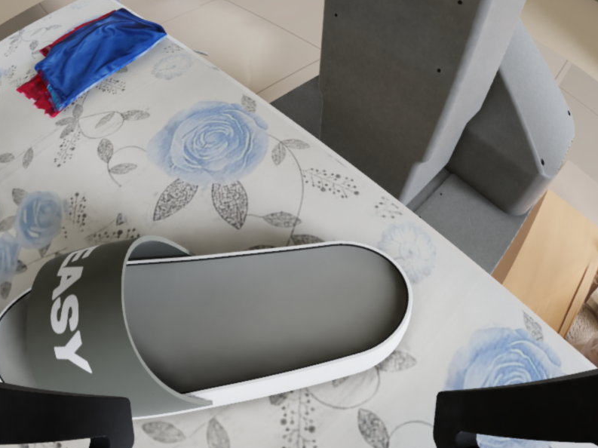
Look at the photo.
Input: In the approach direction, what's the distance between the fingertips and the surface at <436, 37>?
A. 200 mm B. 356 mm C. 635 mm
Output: A
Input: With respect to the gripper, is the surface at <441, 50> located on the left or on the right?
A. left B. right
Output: B
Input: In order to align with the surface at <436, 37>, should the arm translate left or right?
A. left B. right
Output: B
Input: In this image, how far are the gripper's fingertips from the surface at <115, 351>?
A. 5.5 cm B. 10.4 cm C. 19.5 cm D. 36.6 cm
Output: B
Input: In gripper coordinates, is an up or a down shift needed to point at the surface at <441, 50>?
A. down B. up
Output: B
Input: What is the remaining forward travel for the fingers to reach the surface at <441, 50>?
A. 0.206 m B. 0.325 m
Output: A
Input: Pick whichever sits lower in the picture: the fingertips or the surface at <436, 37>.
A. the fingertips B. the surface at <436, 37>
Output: A
